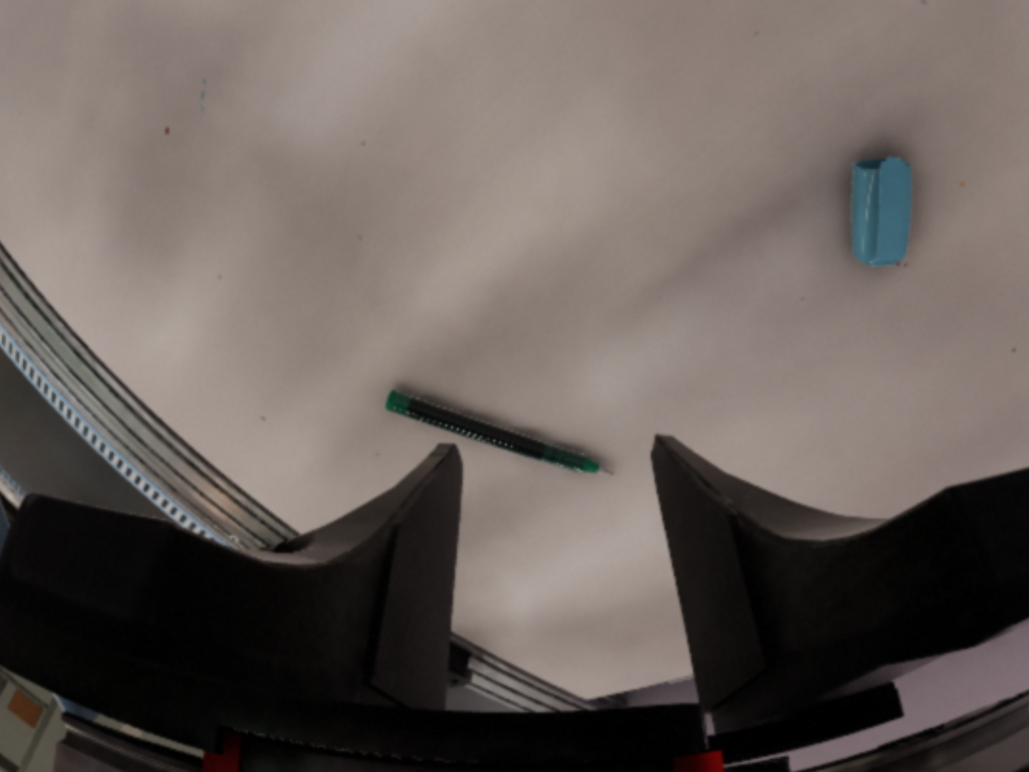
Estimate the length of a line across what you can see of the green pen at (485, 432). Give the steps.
Real span: about 11.7 cm
Edge pixels: (388, 399), (603, 472)
Apparent span = sqrt((603 - 388)^2 + (472 - 399)^2) = 227 px
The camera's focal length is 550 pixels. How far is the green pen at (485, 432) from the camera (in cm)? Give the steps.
Depth = focal length * real span / apparent span = 550 * 11.7 / 227 = 28.3 cm
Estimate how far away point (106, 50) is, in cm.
18.1
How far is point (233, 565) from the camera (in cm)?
4.0
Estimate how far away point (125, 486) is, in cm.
38.6
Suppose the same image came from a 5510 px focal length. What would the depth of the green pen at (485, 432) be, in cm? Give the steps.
Depth = focal length * real span / apparent span = 5510 * 11.7 / 227 = 284.0 cm
